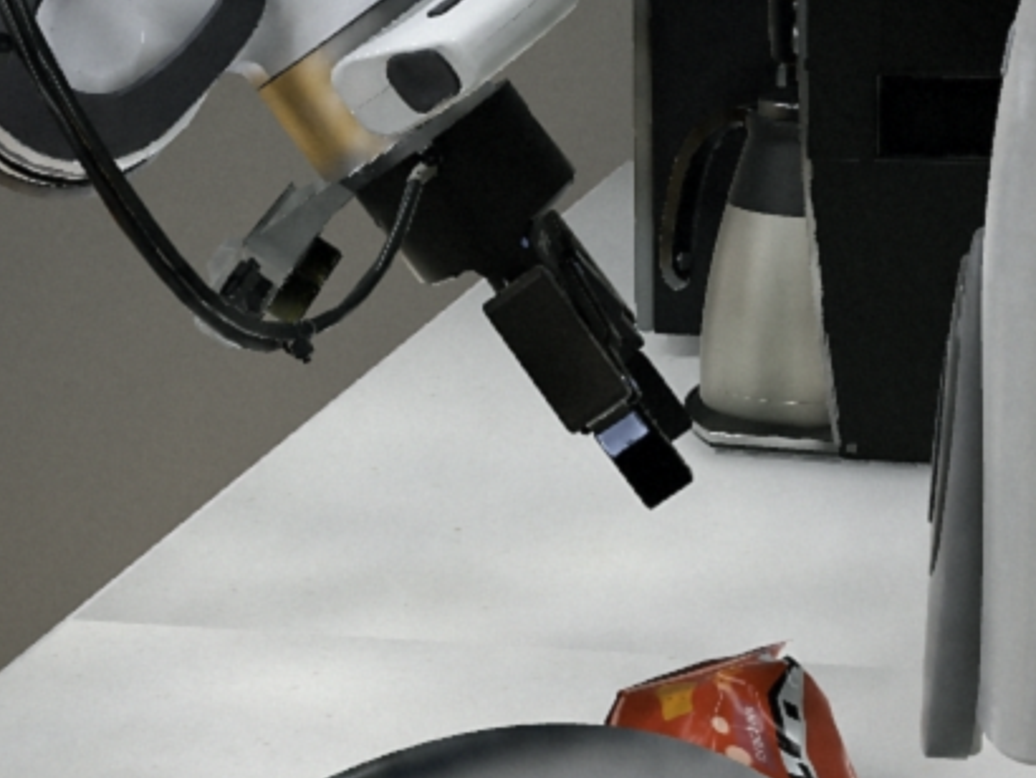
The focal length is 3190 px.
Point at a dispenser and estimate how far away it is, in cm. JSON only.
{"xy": [951, 496], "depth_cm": 84.4}
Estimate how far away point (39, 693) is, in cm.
153.8
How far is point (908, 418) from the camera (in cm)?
191.8
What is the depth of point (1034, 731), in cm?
82.4
